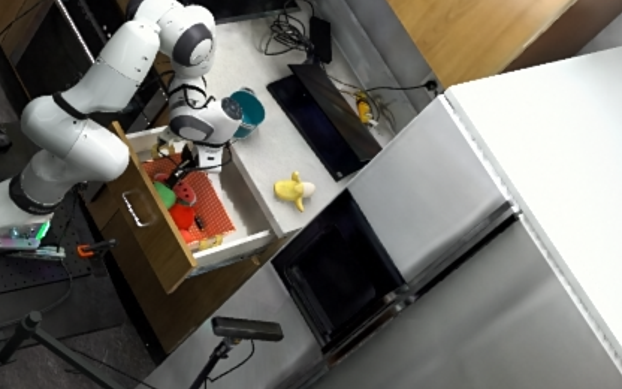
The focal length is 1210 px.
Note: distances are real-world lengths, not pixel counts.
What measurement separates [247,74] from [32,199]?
947 millimetres

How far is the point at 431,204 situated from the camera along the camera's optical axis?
8.815 feet

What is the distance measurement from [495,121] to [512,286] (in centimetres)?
35.4

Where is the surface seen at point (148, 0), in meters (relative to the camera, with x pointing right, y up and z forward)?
(-0.359, 0.428, 2.673)

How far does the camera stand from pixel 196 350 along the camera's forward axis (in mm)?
3380

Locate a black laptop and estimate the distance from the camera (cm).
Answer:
(346, 130), 348.6 cm

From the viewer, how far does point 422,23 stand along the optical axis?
10.314ft

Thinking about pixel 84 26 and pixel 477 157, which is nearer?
pixel 477 157

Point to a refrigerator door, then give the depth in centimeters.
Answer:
[495,331], 263.5 centimeters

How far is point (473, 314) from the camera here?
266.9cm

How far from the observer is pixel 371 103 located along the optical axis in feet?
12.317

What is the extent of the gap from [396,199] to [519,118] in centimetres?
32.7

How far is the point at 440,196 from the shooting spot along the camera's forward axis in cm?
266.5

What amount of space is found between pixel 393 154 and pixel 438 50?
503mm

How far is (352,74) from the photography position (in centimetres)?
378.2

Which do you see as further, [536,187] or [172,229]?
[172,229]

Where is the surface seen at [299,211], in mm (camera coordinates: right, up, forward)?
(-31, -47, 3341)

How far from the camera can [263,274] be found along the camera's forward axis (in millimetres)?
3120
